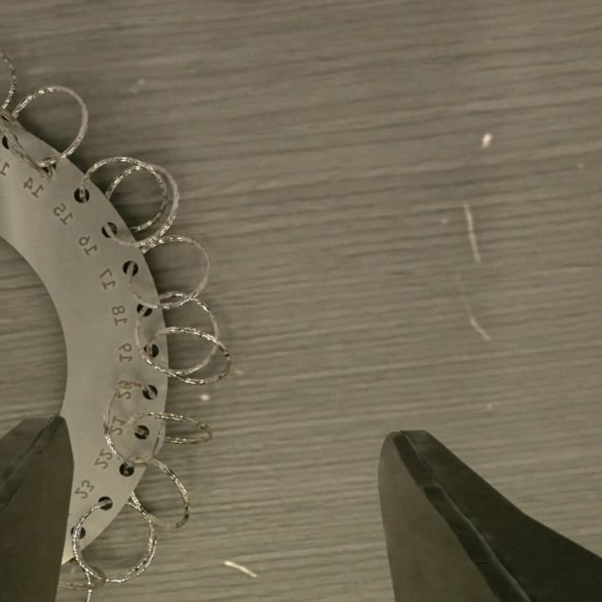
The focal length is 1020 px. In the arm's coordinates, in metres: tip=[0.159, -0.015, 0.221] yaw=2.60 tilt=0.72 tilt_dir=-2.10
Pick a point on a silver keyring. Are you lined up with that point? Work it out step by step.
Silver keyring: at (108, 339)
Spot straight below the gripper: (238, 283)
Offset right in the image ≈ -0.035 m
Offset up in the image ≈ -0.014 m
Image right, in the arm's axes = (cos(yaw), sin(yaw)) = (cos(2.60), sin(2.60)) = (-0.857, 0.516)
Image up, in the arm's axes = (-sin(yaw), cos(yaw)) = (-0.516, -0.857)
Move = offset right × image right + offset up × image up = -0.035 × (-0.857, 0.516) + (-0.014) × (-0.516, -0.857) = (0.037, -0.006) m
Goal = tip + move = (0.159, -0.015) + (0.037, -0.006) = (0.196, -0.021) m
Distance to move = √(0.037² + (-0.006)²) = 0.037 m
Lined up (within 0.02 m)? 0.037 ≥ 0.02, so no
